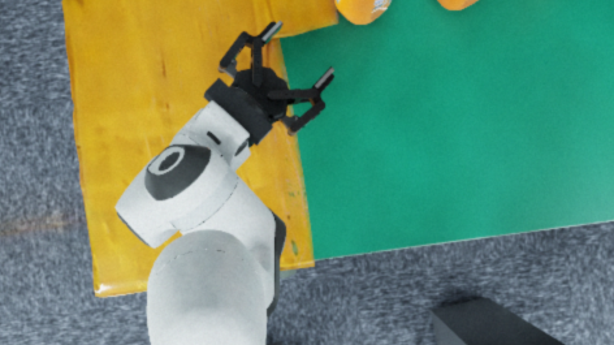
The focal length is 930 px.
- What's the camera's distance to the point at column 65, row 143?
- 2.22 m
- What's the camera's distance to the point at column 113, row 211?
- 1.43 m
- What's the camera's distance to the point at column 37, row 340?
- 2.21 m
- What's the camera's distance to the point at column 279, row 331?
- 2.22 m
- What's the camera's distance to the point at column 596, row 48?
- 1.44 m
- What's the camera's distance to the point at column 142, row 236?
- 1.13 m
- What's the depth to the point at column 411, row 302?
- 2.23 m
